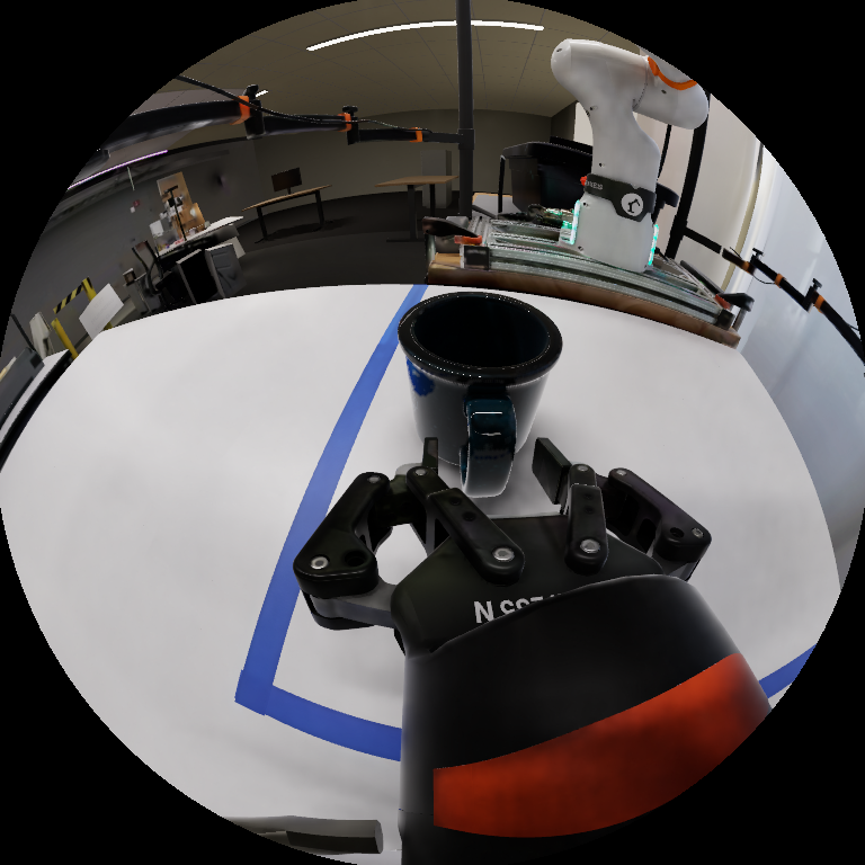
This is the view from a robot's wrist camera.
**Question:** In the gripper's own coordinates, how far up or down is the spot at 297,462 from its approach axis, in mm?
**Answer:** down: 33 mm

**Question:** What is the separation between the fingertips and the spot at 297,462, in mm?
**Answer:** about 152 mm

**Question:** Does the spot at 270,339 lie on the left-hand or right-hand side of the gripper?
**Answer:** left

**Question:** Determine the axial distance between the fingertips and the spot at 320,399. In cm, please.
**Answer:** about 11.0 cm

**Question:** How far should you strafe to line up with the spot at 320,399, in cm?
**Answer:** left: 13.7 cm

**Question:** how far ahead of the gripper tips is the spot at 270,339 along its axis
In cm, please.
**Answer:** about 21.7 cm

